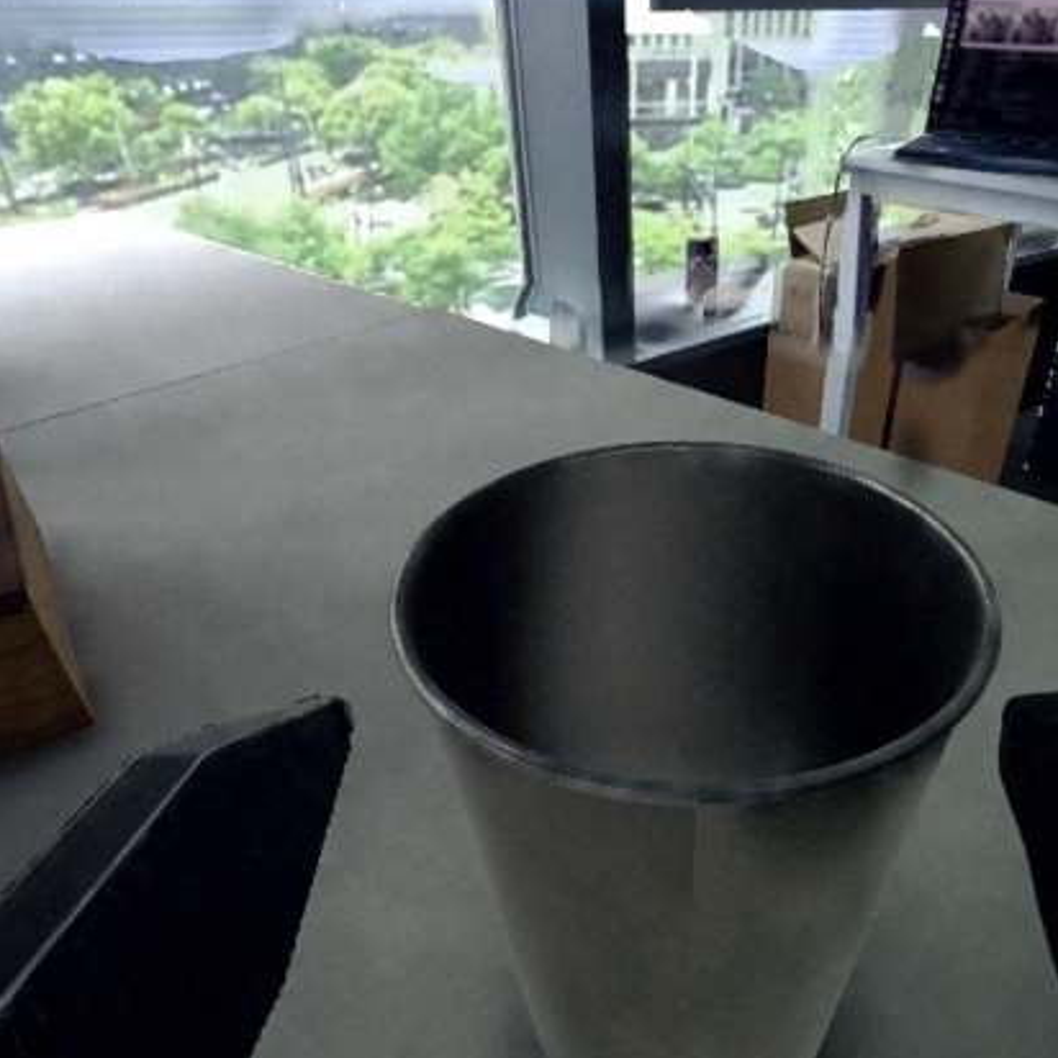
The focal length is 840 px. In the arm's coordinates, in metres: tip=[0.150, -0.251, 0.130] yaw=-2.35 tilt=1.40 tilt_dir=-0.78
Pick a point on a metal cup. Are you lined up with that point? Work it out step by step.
Metal cup: at (766, 725)
Where the gripper would land if it went straight down: (662, 985)
Gap right in the image: about 0.016 m
Gap up in the image: about 0.020 m
Image right, in the arm's axes = (cos(yaw), sin(yaw)) = (cos(-2.35), sin(-2.35)) = (-0.703, -0.711)
Image up, in the arm's axes = (-sin(yaw), cos(yaw)) = (0.711, -0.703)
Move = gap right * image right + gap up * image up = 0.016 * (-0.703, -0.711) + 0.020 * (0.711, -0.703) = (0.003, -0.025) m
New position = tip + move = (0.150, -0.251) + (0.003, -0.025) = (0.153, -0.276) m
Length of the move = sqrt(0.003^2 + (-0.025)^2) = 0.025 m
Lined up (within 0.02 m)? 0.025 >= 0.02, so no
